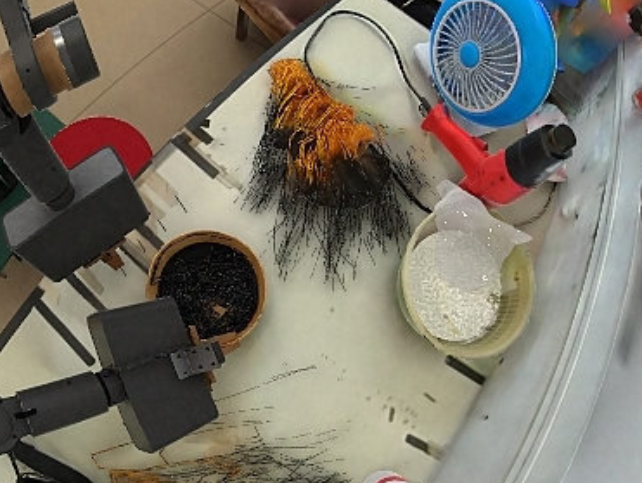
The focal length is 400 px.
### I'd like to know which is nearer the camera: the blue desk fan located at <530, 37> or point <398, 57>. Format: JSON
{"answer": "blue desk fan located at <530, 37>"}

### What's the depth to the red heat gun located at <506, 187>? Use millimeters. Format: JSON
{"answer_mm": 493}

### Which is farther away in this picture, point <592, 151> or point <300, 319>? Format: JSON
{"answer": "point <592, 151>"}

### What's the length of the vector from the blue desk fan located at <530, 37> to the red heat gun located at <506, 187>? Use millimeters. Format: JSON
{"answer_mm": 217}

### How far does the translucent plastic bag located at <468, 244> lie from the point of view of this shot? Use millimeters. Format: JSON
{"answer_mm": 512}

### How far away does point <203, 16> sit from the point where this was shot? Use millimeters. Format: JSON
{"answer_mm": 1461}

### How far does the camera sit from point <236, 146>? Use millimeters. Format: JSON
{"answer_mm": 560}

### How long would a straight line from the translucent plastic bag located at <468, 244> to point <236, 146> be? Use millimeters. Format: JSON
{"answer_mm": 357}

